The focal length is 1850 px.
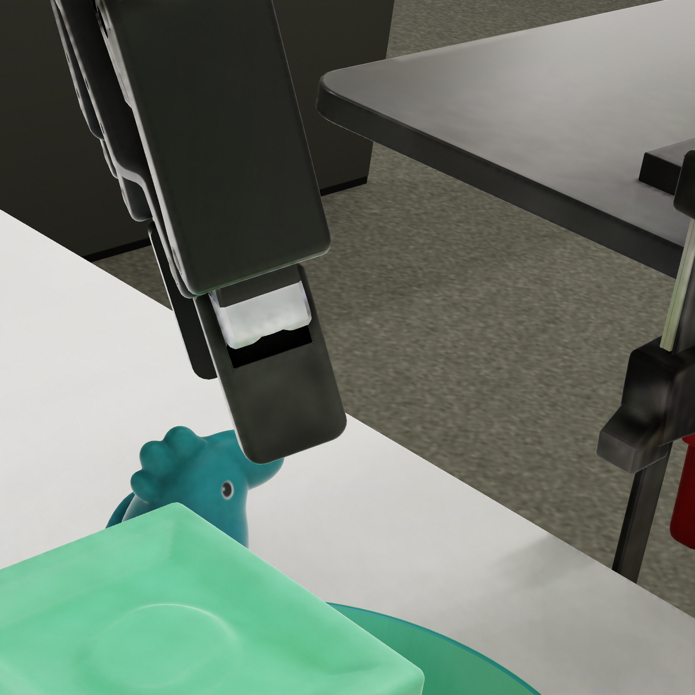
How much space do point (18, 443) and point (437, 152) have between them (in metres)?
0.20

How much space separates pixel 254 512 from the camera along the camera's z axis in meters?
0.69

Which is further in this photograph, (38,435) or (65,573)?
(38,435)

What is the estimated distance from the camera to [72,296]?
820mm

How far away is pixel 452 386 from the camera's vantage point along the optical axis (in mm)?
2150

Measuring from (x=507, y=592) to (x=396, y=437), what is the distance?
1366mm

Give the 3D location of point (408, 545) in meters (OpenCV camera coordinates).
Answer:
(0.022, 0.073, 0.679)

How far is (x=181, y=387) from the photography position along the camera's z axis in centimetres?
76.0

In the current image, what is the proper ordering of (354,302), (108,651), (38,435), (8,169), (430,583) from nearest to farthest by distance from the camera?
(108,651)
(430,583)
(38,435)
(8,169)
(354,302)

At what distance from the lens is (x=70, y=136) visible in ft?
7.20

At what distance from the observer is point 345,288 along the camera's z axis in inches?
92.40

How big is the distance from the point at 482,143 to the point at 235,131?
44.6 centimetres

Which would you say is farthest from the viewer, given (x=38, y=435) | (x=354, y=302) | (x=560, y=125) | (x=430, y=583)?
(x=354, y=302)

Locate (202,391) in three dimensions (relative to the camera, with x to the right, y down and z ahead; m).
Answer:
(-0.060, 0.018, 0.760)

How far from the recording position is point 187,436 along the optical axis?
587 mm

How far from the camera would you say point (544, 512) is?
6.330ft

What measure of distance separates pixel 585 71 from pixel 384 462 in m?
0.24

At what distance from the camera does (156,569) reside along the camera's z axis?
275mm

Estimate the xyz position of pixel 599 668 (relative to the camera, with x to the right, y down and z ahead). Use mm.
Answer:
(86, 109, 628)

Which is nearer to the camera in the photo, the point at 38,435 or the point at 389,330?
the point at 38,435

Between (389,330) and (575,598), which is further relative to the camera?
(389,330)

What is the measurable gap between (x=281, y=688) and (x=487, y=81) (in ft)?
1.96

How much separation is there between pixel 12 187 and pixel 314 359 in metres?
1.85
